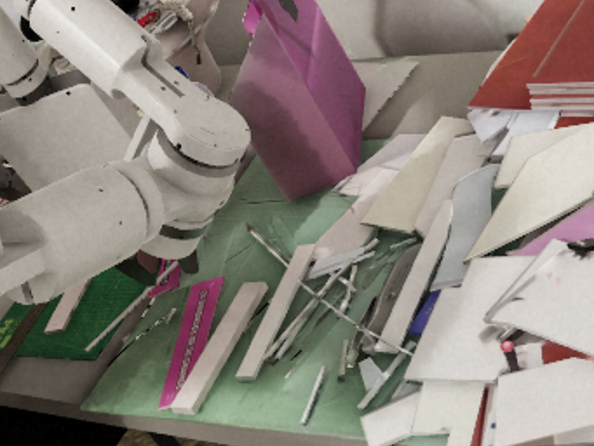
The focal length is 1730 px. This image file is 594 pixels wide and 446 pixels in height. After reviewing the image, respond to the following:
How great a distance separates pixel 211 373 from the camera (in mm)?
1916

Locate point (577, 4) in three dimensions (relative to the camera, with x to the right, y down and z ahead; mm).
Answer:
(324, -253, 2018)

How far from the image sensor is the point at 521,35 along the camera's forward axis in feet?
6.647

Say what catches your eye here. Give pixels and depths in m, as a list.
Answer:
- pink upright container [290, 117]: 2.040 m
- white board offcut [525, 206]: 1.815 m
- white strip [201, 387]: 1.905 m

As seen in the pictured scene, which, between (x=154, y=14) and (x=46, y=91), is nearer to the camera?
(x=46, y=91)

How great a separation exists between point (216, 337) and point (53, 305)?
34.0 centimetres

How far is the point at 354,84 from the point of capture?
2.191 m

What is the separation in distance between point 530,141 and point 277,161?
339 mm

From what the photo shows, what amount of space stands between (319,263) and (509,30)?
49.5cm

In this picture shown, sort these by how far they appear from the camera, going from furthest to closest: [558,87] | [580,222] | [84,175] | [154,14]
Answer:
[154,14] → [558,87] → [580,222] → [84,175]

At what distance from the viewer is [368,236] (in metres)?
1.972

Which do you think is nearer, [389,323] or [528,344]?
[528,344]

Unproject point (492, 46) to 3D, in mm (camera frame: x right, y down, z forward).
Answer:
(259, -235, 2316)

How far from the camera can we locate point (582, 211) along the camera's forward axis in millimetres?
1748

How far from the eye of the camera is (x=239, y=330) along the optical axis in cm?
196.0

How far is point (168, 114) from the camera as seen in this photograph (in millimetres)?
1666

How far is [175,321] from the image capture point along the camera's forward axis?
2.053 metres

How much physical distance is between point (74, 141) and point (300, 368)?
1.134 ft
